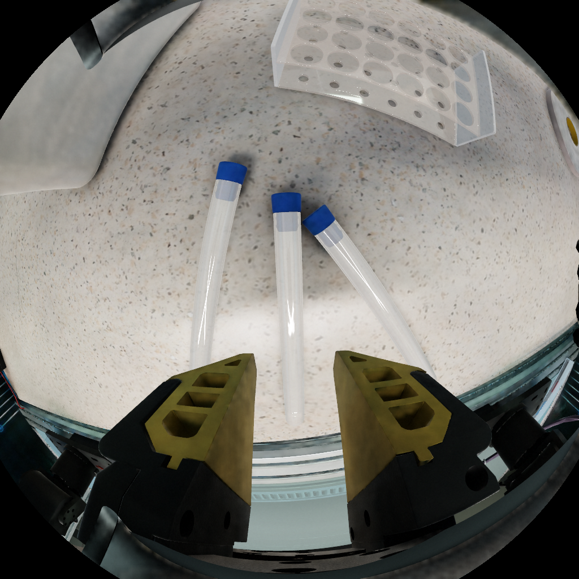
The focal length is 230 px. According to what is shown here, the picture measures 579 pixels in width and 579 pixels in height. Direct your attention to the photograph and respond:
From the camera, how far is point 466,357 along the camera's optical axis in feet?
0.519

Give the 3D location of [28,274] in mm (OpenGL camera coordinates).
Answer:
(-276, 16, -131)

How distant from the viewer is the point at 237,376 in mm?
72

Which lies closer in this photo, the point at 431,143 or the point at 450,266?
the point at 431,143

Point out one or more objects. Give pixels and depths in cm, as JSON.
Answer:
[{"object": "clear test tube", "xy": [290, 363], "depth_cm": 13.6}, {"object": "test tube rack", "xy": [463, 120], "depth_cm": 9.6}]

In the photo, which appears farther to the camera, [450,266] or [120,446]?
[450,266]

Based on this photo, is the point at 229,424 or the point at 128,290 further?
the point at 128,290

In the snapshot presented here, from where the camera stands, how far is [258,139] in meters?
0.113

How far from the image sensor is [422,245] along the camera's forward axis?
0.432ft

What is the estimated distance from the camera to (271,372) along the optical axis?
0.155 metres

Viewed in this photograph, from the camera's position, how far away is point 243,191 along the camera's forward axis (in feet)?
0.401

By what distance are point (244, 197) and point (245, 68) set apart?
0.302 ft

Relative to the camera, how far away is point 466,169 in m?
0.116

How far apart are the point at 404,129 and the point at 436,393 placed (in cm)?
14.8

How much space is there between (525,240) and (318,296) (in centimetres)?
20.4

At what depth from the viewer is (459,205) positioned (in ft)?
0.405

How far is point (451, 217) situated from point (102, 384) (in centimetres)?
33.2

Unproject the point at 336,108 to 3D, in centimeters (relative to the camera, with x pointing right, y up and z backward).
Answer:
(2.8, 10.9, -10.8)
